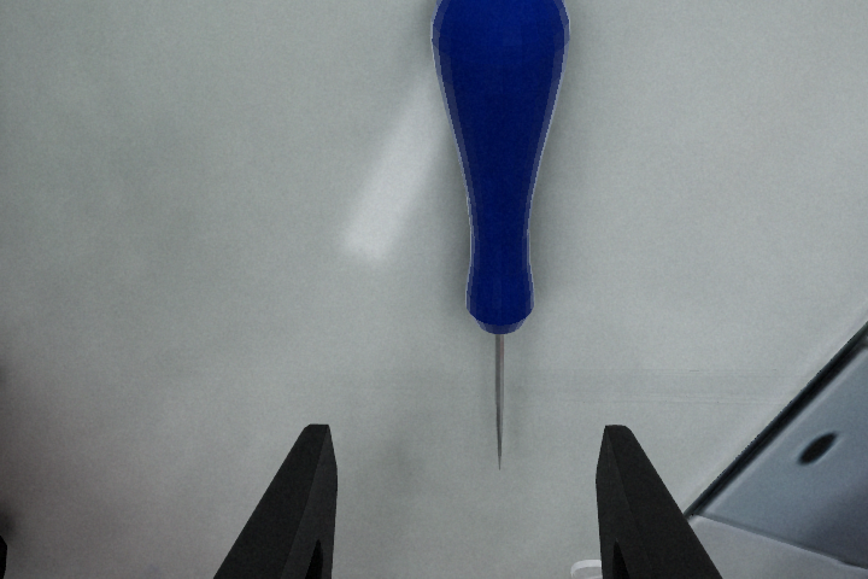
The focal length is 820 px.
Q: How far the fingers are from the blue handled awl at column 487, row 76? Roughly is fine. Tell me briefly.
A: My estimate: 5 cm.
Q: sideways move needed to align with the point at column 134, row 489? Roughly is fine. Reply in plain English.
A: Roughly 8 cm to the left for the point at column 134, row 489.
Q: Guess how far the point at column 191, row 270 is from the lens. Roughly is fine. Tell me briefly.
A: Maybe 16 cm.
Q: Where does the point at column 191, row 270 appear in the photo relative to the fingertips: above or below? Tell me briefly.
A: In the photo, the point at column 191, row 270 is above the fingertips.
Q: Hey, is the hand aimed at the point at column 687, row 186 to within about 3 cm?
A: no
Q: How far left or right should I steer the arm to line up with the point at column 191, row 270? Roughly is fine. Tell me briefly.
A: Roughly 6 cm to the left.
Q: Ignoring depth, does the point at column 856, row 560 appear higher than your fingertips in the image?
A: No.
